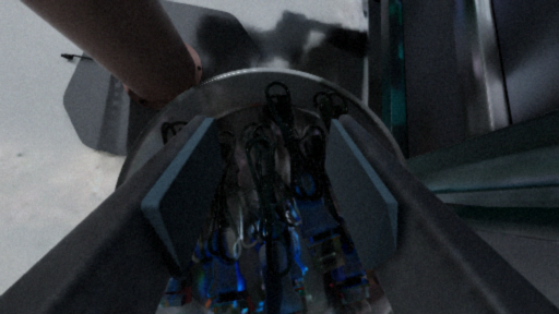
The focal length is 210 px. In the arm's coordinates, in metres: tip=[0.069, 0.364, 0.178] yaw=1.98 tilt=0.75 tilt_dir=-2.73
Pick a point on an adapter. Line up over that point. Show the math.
Adapter: pixel (323, 251)
Spot straight below the gripper: (274, 183)
Offset right in the image ≈ 0.042 m
Offset up in the image ≈ -0.062 m
Image right, in the arm's axes = (cos(yaw), sin(yaw)) = (cos(1.98), sin(1.98)) = (-0.398, 0.917)
Image up, in the arm's axes = (-sin(yaw), cos(yaw)) = (-0.917, -0.398)
Move = offset right × image right + offset up × image up = 0.042 × (-0.398, 0.917) + (-0.062) × (-0.917, -0.398) = (0.040, 0.063) m
Target = tip + move = (0.069, 0.364) + (0.040, 0.063) = (0.109, 0.427) m
Length of the move = √(0.040² + 0.063²) = 0.075 m
Lined up already (within 0.02 m)? 0.075 ≥ 0.02, so no
